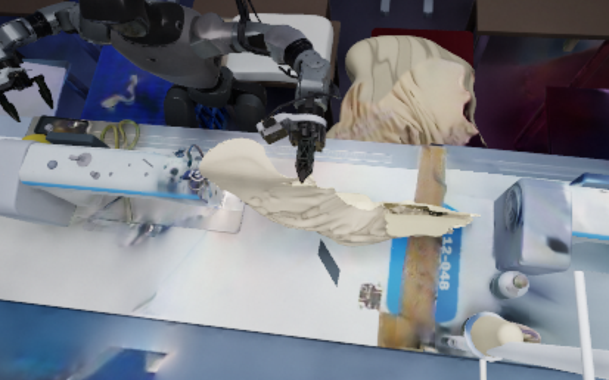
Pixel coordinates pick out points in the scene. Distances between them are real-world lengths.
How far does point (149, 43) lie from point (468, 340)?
0.89 m

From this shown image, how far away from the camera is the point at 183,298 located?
1.08 meters

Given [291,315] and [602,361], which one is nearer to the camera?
[602,361]

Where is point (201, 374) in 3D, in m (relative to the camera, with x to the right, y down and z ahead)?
(-0.250, 0.452, 1.068)

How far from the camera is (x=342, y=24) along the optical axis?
7.236 ft

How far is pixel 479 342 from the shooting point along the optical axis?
66.3 centimetres

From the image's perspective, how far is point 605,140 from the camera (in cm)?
137.3

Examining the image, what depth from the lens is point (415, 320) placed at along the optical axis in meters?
0.99

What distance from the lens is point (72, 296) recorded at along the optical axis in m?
1.12

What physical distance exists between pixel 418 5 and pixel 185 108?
4.898ft

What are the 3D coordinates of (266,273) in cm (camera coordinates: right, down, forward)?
(-9.4, 20.8, 107.2)

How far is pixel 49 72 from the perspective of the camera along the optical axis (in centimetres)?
176.8

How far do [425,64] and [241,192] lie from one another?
0.94m

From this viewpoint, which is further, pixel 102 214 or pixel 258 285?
pixel 102 214

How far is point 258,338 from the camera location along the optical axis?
1076 millimetres

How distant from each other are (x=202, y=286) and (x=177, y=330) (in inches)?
5.41

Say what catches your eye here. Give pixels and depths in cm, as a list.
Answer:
- thread stand [493,342]: 61.7 cm
- small bottle [505,283]: 88.2 cm
- cream cloth garment [285,206]: 82.4 cm
- white machine [134,180]: 95.9 cm

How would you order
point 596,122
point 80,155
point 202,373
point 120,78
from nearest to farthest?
point 80,155 → point 202,373 → point 596,122 → point 120,78
